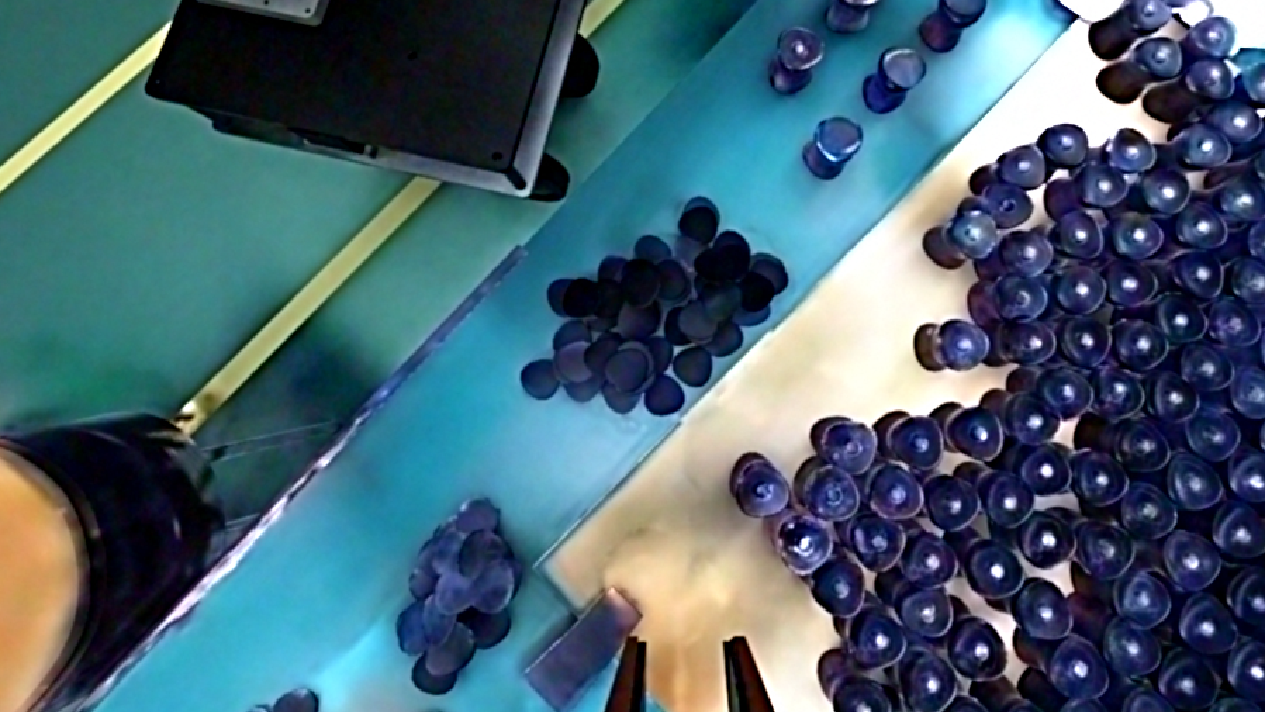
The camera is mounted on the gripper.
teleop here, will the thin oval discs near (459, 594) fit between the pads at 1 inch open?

no

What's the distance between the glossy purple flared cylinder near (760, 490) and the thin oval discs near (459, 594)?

5.4 inches

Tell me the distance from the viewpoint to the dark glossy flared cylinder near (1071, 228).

7.9 inches

